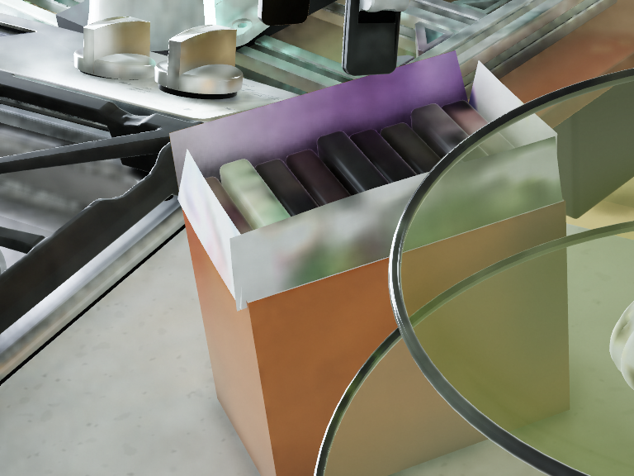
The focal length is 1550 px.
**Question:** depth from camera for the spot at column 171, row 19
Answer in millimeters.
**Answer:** 1246 millimeters

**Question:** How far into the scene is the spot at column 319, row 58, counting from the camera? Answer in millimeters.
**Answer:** 1237 millimeters

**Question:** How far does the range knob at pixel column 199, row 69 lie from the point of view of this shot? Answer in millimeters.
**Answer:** 904 millimeters

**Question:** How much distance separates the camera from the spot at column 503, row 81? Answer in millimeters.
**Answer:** 1245 millimeters

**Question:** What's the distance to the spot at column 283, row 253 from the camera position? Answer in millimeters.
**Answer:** 573 millimeters

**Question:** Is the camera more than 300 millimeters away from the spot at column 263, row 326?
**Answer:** yes

